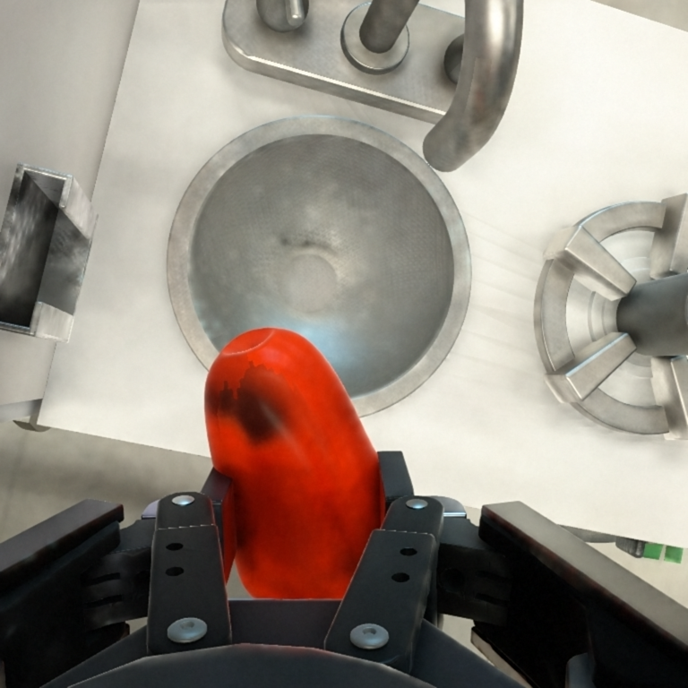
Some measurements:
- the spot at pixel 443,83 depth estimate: 38 cm
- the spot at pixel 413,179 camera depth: 39 cm
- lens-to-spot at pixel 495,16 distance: 23 cm
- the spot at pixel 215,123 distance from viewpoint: 37 cm
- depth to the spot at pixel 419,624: 11 cm
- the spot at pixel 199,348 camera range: 36 cm
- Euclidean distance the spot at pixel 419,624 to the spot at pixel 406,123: 33 cm
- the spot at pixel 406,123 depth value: 39 cm
